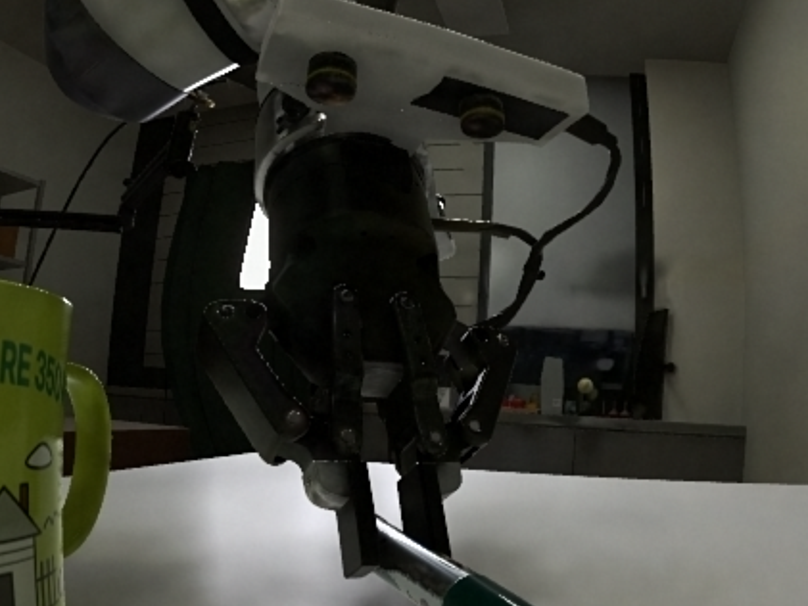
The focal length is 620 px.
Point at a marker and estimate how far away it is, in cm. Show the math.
Pixel: (411, 557)
Endpoints: (399, 592), (427, 544)
Size in the image = √((427 − 399)² + (592 − 544)²) = 56 px
Actual size ≈ 1.7 cm
Distance = focal length × actual size ÷ size in the image = 620 × 1.7 ÷ 56 = 18.8 cm
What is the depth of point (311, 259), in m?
0.242
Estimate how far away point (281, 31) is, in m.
0.183
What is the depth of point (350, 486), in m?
0.205
